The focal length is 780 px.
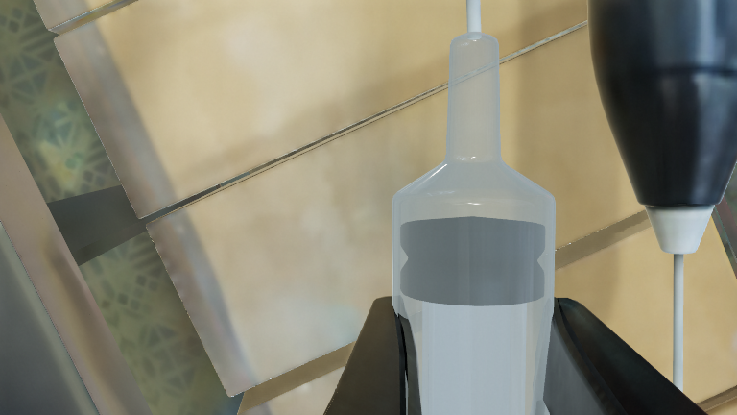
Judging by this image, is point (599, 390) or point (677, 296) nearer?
point (599, 390)

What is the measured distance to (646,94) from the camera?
0.136 m

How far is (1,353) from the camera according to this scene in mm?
155

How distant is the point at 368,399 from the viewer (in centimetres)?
6.9

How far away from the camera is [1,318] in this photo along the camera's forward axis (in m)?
0.154

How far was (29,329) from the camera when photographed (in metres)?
0.155

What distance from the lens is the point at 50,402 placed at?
0.156m

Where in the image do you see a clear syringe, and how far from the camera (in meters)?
[482,253], 0.082 meters

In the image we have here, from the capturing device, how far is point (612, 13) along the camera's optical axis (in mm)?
137

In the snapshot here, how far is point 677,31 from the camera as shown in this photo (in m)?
0.132

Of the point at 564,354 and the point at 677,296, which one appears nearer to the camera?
the point at 564,354

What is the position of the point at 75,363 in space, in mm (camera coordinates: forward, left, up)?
(157, 59, -31)

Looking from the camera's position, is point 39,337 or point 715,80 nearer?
point 715,80

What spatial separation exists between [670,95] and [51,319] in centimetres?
12.5

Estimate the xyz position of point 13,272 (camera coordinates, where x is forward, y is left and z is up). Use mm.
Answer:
(154, 70, -13)
